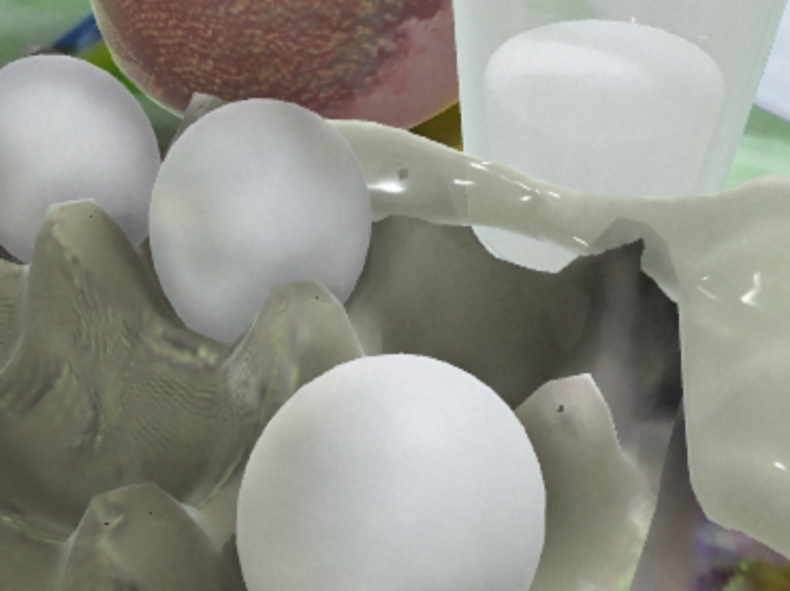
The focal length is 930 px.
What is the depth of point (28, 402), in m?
0.170
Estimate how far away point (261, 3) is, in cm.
22.3
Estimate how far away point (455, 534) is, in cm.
11.4
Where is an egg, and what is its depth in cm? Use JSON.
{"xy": [447, 542], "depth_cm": 11.3}
